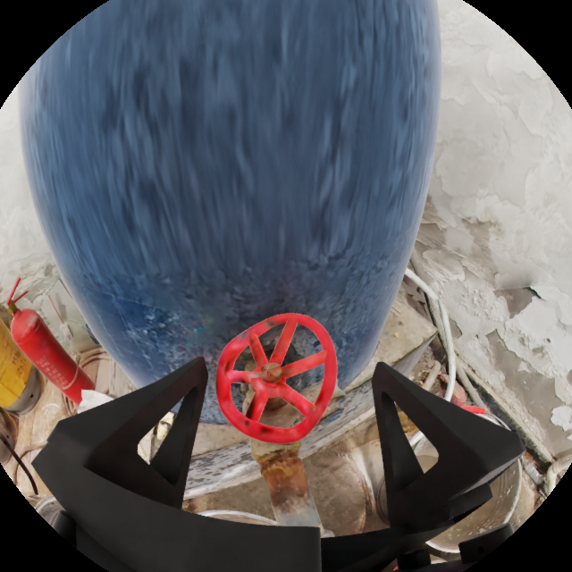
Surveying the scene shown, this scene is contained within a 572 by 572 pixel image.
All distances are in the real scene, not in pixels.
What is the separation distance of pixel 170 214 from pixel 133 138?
0.143ft

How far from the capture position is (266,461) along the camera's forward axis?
0.379 ft

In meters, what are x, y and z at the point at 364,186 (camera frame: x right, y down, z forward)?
(0.046, -0.059, 0.123)

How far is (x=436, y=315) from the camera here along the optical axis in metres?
0.729

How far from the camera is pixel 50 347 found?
1.558 ft

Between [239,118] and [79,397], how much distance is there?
3.514 ft

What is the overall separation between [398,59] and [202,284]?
18.5 cm

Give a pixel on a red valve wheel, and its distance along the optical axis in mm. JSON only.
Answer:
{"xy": [329, 383], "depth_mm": 100}

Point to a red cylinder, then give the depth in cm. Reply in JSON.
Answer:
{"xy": [38, 336], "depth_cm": 42.8}

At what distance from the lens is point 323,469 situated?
0.532 meters

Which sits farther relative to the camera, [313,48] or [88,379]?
[88,379]

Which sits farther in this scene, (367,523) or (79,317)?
(79,317)

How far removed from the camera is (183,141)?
0.270ft

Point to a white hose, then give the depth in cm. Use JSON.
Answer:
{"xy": [453, 367], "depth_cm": 38.1}

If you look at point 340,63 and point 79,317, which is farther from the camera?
point 79,317

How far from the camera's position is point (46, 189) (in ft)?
0.284

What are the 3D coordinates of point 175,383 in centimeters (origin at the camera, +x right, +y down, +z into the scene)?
(-4.1, 3.6, 7.4)

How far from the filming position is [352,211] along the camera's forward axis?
13.0cm

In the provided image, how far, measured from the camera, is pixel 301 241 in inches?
5.07

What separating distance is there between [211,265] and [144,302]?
60 mm
